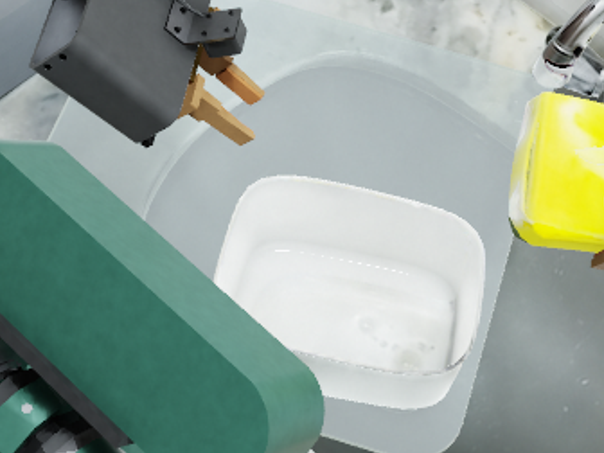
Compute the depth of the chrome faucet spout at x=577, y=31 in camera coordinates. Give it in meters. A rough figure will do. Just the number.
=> 1.07
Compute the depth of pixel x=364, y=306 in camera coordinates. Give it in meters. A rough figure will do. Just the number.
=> 1.16
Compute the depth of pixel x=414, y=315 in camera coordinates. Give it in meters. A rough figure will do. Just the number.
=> 1.16
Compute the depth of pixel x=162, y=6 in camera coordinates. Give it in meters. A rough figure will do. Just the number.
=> 1.00
